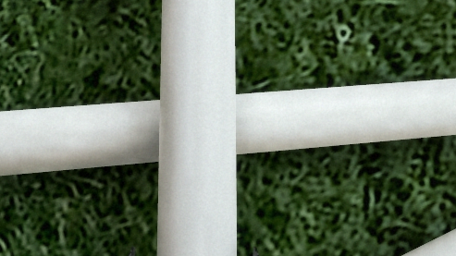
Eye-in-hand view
Say whether the arm needs to shift left or right to align with the surface at (67, 59).
left
What distance along the pointing axis separates the jaws from the surface at (67, 59)? Report lengths in centimetres.
7.6
What is the vertical displacement of the surface at (67, 59) from the gripper axis in the end effector's frame? Report lengths in centimetres.
up by 5.2
